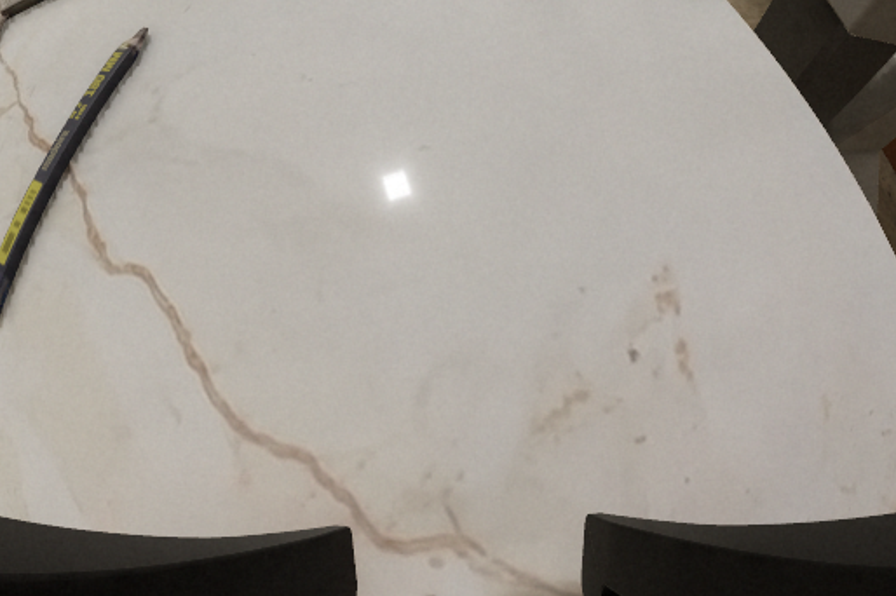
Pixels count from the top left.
What translation, sideways and vertical only, points the jaws at the surface at [713, 359]? Answer: 0.073 meters right / 0.023 meters up
Which way should the end effector shift to line up with the surface at [86, 410], left or right? Answer: left
Measure how far the surface at [311, 209] is from the gripper's fingertips. Answer: 0.114 meters
Estimate how much forward motion is left before the fingertips draw even with the surface at [713, 359]. Answer: 0.063 meters
How much more must the gripper move forward for its fingers to be level with the surface at [86, 410]? Answer: 0.050 meters
